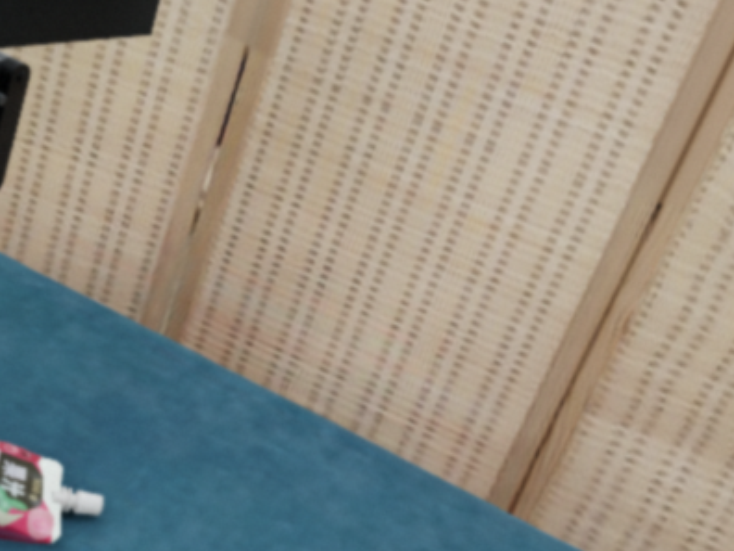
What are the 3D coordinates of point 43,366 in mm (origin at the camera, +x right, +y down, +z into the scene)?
(-279, 78, 891)

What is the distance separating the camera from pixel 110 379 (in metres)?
0.91

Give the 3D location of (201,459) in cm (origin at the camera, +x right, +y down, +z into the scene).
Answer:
(-13.6, 15.0, 85.0)

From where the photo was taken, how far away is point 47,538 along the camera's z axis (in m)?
0.69

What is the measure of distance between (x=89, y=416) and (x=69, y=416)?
0.02 m

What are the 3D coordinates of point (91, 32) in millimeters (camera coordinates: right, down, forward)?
(-93, -82, 353)

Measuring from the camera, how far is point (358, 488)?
35.11 inches

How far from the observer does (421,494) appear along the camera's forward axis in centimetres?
91.8

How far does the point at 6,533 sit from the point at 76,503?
57 mm

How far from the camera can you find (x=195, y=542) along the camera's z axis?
2.476ft

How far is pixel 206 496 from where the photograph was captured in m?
0.81

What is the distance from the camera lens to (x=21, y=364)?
882mm

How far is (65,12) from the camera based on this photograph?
13.19 inches

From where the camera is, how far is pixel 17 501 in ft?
2.29

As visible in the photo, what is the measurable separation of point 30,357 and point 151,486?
18.7 cm
